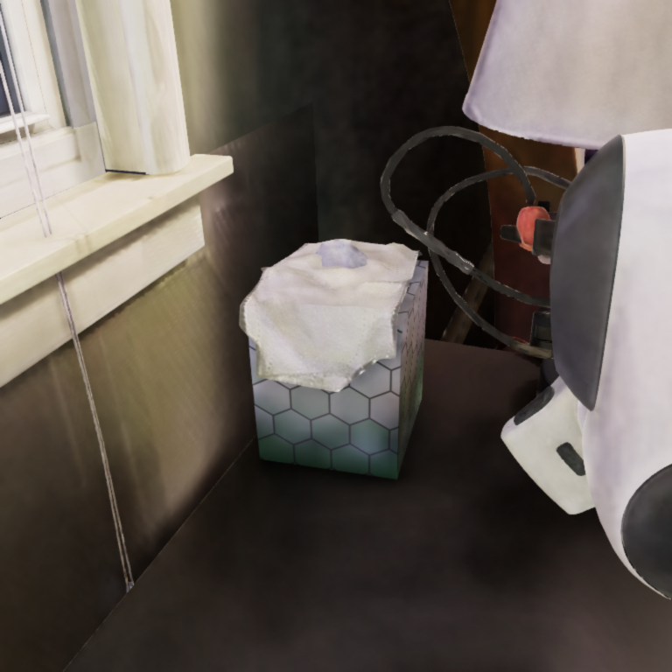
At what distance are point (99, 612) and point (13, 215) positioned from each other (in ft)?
1.105

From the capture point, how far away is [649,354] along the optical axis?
24.9 centimetres

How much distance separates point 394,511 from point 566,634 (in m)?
0.136

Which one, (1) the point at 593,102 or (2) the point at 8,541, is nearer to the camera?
(1) the point at 593,102

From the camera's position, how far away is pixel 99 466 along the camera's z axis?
57.5 centimetres

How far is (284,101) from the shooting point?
797 millimetres

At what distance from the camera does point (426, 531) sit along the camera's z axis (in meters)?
0.473

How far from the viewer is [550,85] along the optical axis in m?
0.413

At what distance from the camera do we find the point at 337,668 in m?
0.385

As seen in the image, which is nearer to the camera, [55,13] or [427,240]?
[427,240]

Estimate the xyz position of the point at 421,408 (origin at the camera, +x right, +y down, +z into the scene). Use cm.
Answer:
(7.2, 6.1, 59.9)

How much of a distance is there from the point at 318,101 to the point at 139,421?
475 millimetres

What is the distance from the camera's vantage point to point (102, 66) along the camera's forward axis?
21.56 inches

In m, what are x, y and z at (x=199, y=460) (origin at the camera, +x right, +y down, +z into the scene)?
(-0.140, 0.128, 0.732)

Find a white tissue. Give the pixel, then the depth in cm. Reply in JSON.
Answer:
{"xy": [320, 304], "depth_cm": 45.9}

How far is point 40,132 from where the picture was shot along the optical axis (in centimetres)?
52.0

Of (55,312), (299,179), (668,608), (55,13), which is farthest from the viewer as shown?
(299,179)

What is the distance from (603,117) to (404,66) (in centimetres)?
87.8
